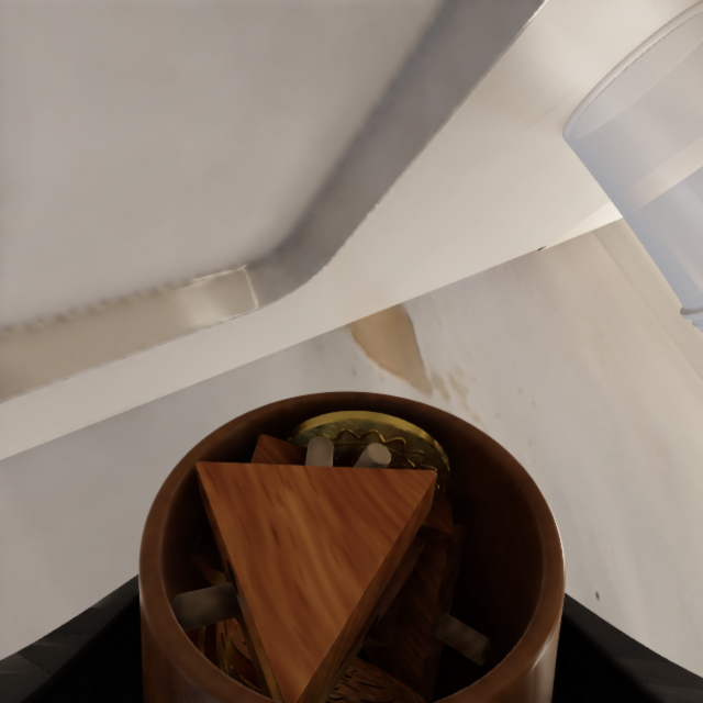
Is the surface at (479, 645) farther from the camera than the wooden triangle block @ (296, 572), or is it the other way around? surface at (479, 645)
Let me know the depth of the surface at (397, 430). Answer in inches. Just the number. 3.6
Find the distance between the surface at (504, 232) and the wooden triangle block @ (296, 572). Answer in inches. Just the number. 19.3
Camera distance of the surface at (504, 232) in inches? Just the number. 19.6
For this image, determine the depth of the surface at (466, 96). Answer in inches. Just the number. 5.0
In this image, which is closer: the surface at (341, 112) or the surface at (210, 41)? surface at (210, 41)
